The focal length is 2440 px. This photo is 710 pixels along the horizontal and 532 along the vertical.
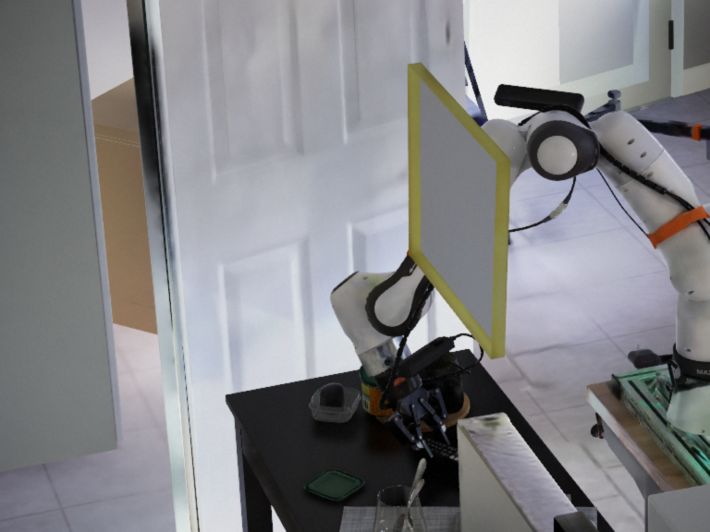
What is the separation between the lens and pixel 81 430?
19.773ft

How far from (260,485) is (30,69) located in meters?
1.362

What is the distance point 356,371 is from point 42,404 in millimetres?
1435

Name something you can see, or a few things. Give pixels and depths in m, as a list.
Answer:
- clear plastic container [349, 394]: 4.631 m
- flat green lid [339, 482]: 4.367 m

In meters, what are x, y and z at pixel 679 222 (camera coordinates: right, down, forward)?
(0.561, -0.076, 4.211)

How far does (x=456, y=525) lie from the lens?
13.800 ft

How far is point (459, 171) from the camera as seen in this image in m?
3.045

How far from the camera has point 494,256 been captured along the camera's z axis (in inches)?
115.08

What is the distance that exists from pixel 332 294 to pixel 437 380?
0.257 m

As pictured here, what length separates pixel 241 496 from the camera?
187.80 inches

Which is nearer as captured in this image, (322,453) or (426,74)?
(426,74)

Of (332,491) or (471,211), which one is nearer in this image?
(471,211)

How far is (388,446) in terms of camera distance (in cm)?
448.6

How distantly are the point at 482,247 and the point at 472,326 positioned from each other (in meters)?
0.123

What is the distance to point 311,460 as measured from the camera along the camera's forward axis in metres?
4.454

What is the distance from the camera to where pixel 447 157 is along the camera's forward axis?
10.117 feet

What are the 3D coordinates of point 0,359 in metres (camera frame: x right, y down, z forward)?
(-0.855, 0.226, 5.882)
